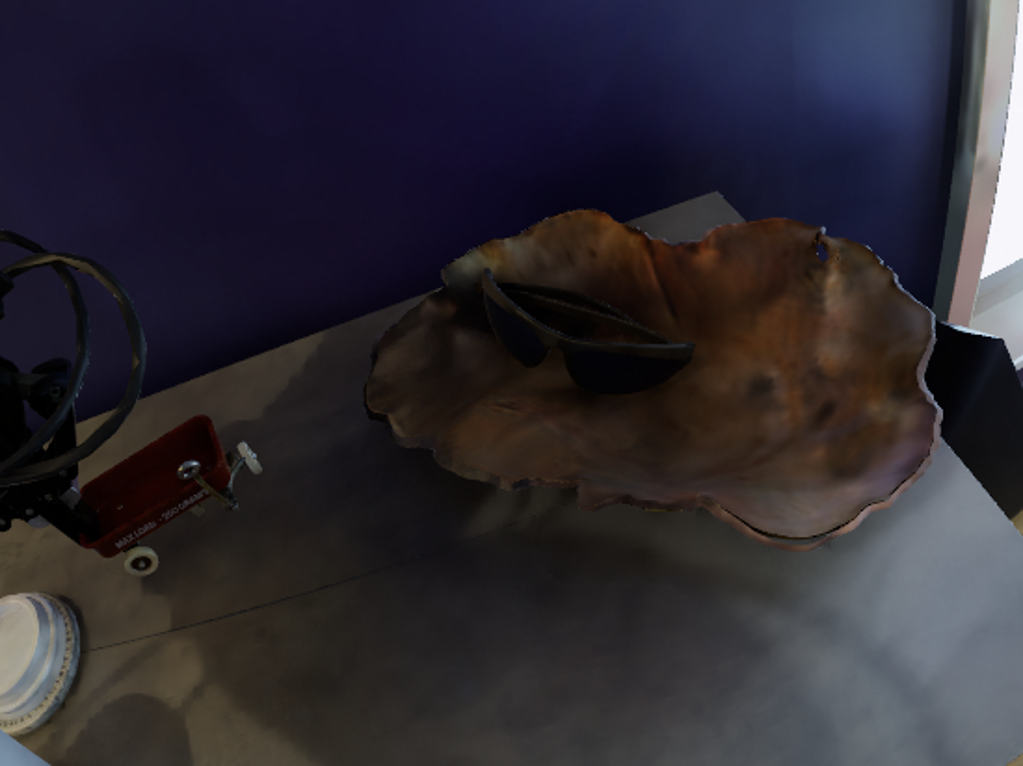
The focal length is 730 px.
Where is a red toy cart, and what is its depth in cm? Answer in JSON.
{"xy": [142, 504], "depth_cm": 35.9}
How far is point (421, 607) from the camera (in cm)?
34.5
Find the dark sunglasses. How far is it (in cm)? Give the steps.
Pixel: (597, 357)
Opposite edges: (485, 302), (670, 377)
Size in the image = √((670 − 485)² + (377 − 302)²) = 200 px
Actual size ≈ 11.5 cm
Distance = focal length × actual size ÷ size in the image = 730 × 11.5 ÷ 200 = 42.0 cm
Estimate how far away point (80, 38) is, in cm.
38.2
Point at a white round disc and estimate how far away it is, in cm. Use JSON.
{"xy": [21, 727], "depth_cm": 29.3}
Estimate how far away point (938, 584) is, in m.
0.296
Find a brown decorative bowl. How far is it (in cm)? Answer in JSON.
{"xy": [841, 435], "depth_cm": 34.9}
